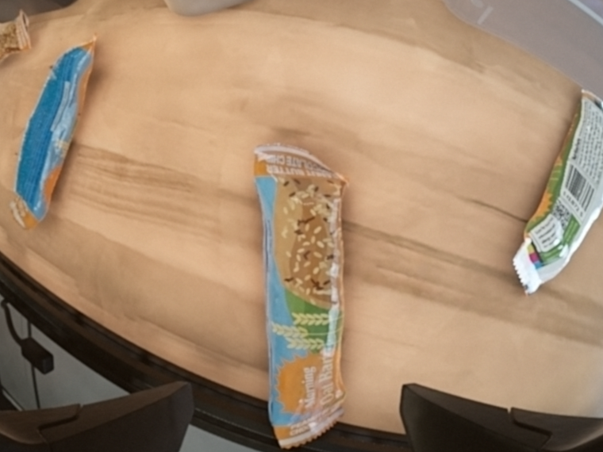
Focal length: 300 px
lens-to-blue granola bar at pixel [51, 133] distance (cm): 12.7
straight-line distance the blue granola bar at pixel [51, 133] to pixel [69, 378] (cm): 181.0
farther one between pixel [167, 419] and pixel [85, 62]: pixel [85, 62]
